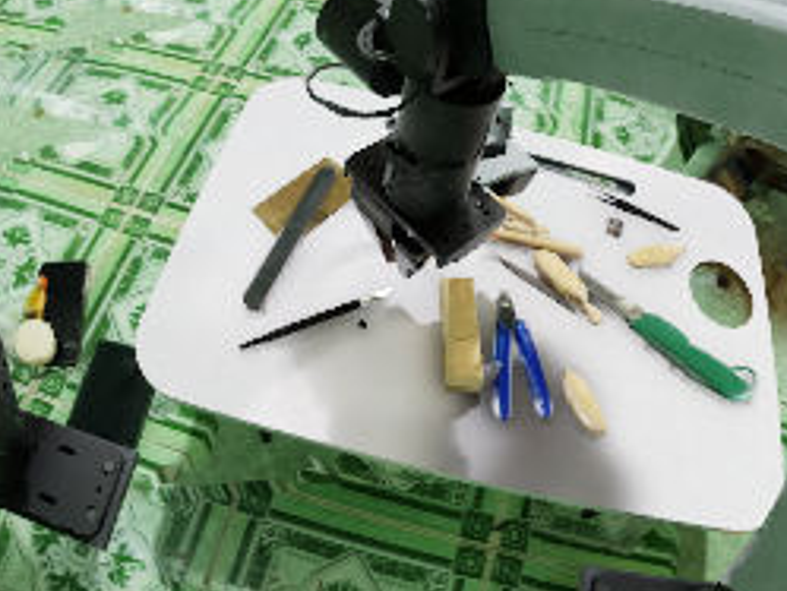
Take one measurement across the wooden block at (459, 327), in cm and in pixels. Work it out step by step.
True span ≈ 9.6 cm
Endpoints: (456, 278), (464, 391)
Span in the image = sqrt((464 - 456)^2 + (391 - 278)^2) = 113 px
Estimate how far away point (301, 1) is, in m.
1.168
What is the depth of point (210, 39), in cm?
108.1
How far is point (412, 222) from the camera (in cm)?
43.3
